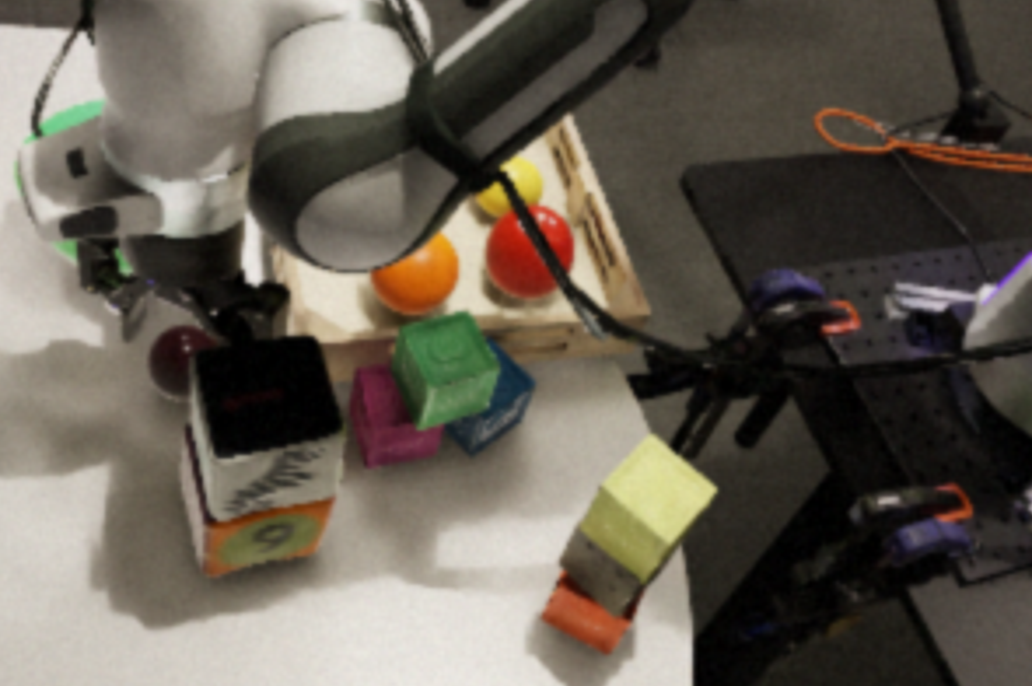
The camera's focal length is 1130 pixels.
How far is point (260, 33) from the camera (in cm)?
59.0
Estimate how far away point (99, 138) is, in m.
0.648
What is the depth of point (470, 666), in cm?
74.5
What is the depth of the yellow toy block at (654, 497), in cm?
70.9
